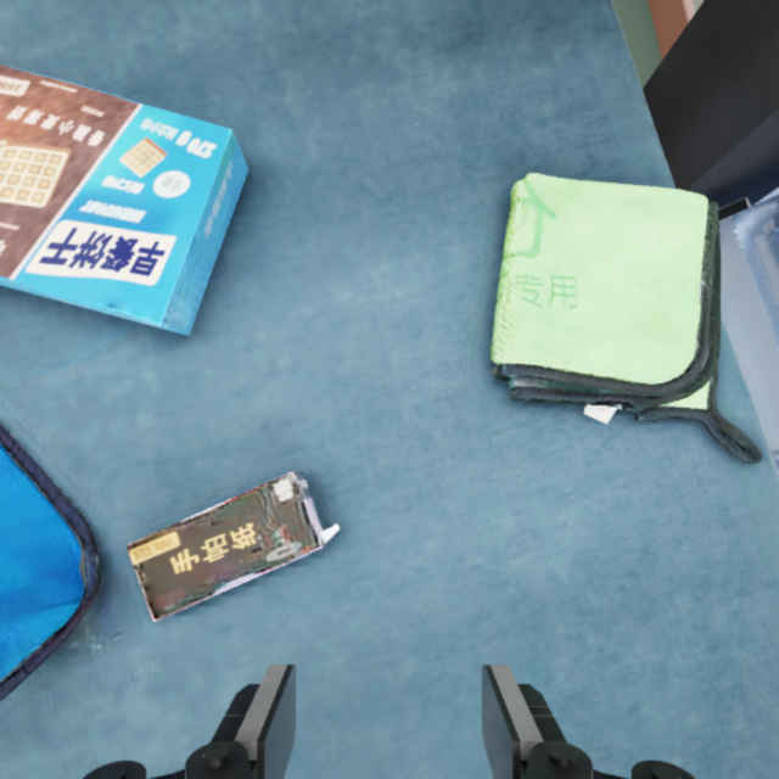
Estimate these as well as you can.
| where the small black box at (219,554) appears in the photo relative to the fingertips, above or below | above |
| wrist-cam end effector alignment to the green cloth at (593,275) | 5.4 inches right, 6.4 inches up |
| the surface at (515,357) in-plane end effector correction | 3.2 inches right, 4.2 inches up |
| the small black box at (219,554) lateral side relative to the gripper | left |
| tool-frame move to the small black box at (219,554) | 4.0 inches left, 0.5 inches down, 7.2 inches forward |
